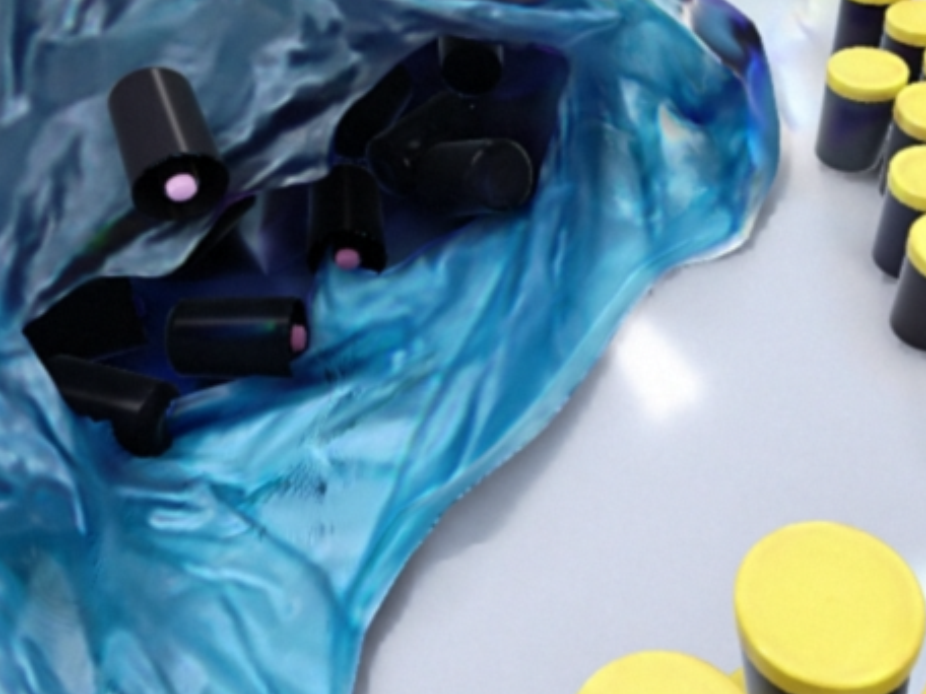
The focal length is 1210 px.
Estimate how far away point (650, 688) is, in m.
0.194
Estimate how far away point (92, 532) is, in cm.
33.4
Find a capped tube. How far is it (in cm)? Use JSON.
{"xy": [849, 664], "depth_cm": 19.7}
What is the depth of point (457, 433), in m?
0.390
